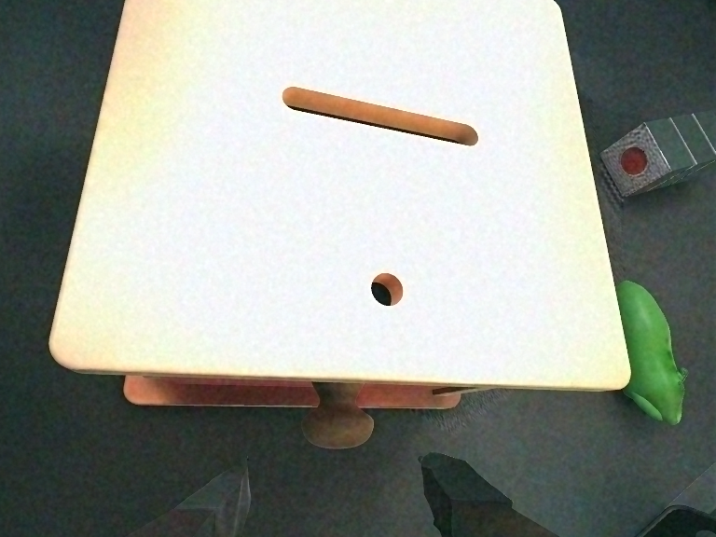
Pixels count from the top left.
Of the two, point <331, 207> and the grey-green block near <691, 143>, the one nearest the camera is point <331, 207>.
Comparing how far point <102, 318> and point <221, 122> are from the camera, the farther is point <221, 122>.
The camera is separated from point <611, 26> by 380 millimeters.
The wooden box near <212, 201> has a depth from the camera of 111 millimeters.
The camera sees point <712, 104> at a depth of 390 millimeters.
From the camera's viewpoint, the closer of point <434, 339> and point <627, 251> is point <434, 339>.
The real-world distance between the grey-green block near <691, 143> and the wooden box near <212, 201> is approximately 318 millimeters.
